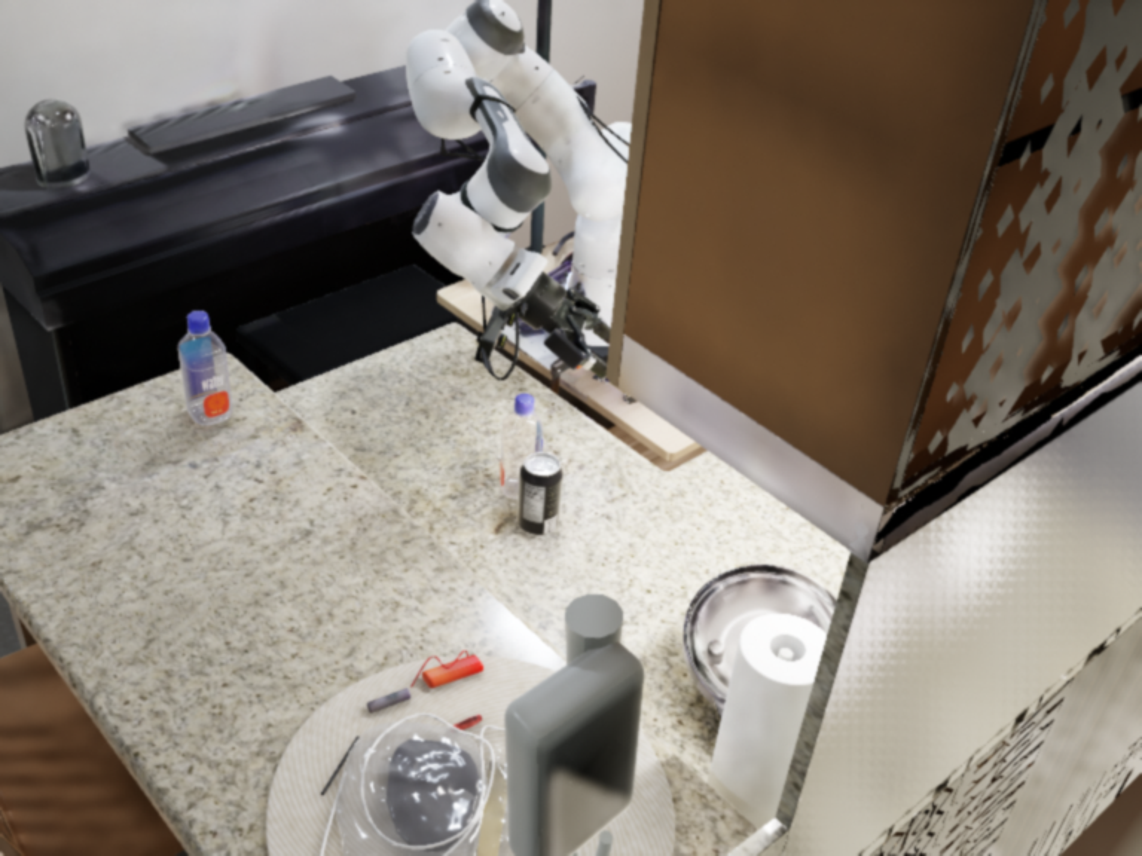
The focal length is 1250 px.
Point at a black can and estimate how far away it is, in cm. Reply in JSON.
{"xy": [536, 482], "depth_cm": 185.4}
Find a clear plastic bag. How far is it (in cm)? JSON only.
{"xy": [442, 785], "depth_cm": 138.2}
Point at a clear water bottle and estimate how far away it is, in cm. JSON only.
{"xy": [216, 396], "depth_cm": 186.5}
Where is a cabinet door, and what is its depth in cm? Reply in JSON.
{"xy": [640, 86], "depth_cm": 104.7}
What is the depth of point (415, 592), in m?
1.650
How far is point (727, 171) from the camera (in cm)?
100.7
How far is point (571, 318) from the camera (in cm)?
179.4
